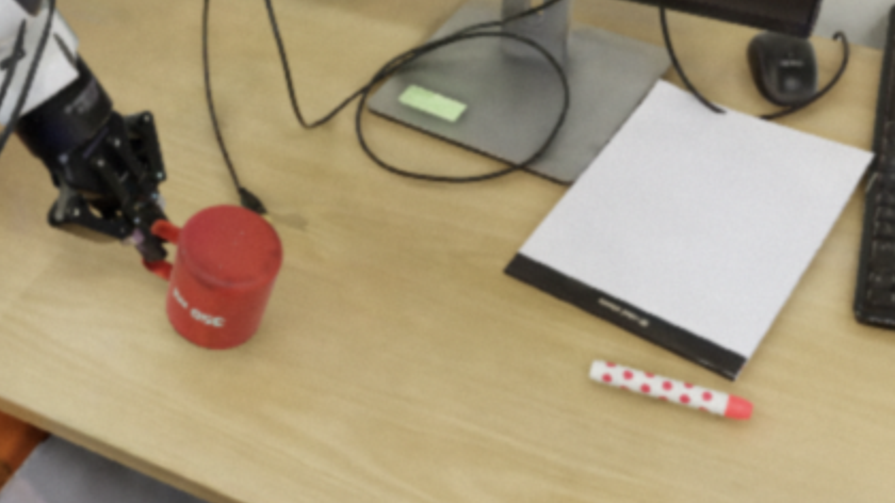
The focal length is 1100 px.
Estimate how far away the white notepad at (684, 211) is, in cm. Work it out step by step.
Physical size ~ 21.5 cm
Edges: (594, 160), (801, 278)
Size in pixels = sqrt((801 - 594)**2 + (278 - 160)**2) = 238 px
Distance from the camera = focal length * physical size / size in pixels = 1100 * 21.5 / 238 = 99.4 cm
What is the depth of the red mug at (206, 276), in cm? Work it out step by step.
Physical size ~ 12.0 cm
Edges: (185, 339), (230, 205)
Size in pixels = sqrt((230 - 185)**2 + (339 - 205)**2) = 141 px
Distance from the camera = focal length * physical size / size in pixels = 1100 * 12.0 / 141 = 93.6 cm
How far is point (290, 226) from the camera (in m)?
1.04
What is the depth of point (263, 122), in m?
1.14
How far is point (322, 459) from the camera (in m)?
0.87
